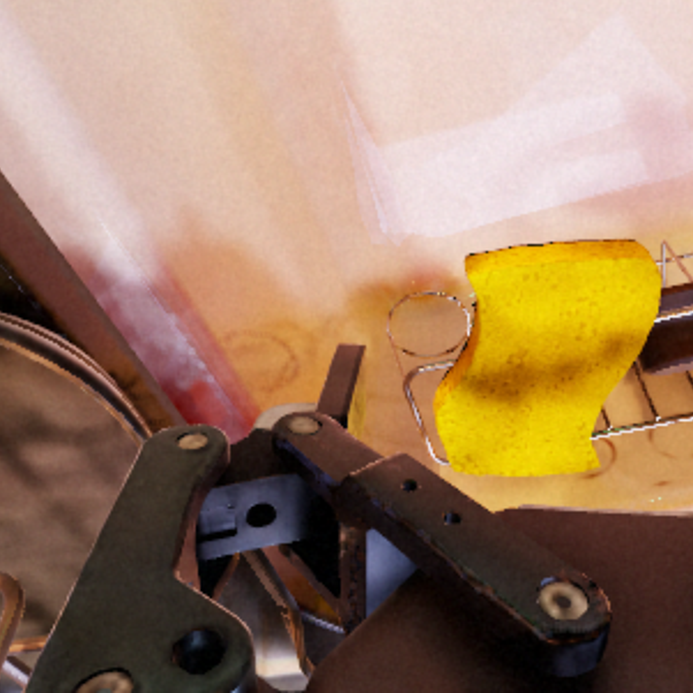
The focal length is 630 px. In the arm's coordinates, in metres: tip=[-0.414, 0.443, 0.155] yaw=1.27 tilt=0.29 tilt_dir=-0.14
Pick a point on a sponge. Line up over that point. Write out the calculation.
Sponge: pixel (532, 309)
Where the gripper would land: (457, 94)
Gap right in the image ≈ 0.017 m
Gap up in the image ≈ -0.025 m
Image right, in the arm's axes = (cos(yaw), sin(yaw)) = (cos(1.27), sin(1.27)) = (0.296, 0.955)
Image up, in the arm's axes = (-sin(yaw), cos(yaw)) = (-0.955, 0.296)
Move = gap right × image right + gap up × image up = 0.017 × (0.296, 0.955) + (-0.025) × (-0.955, 0.296) = (0.029, 0.009) m
Goal = tip + move = (-0.414, 0.443) + (0.029, 0.009) = (-0.385, 0.452) m
Distance to move = √(0.029² + 0.009²) = 0.030 m
Lined up before moving (within 0.02 m)? 0.030 ≥ 0.02, so no
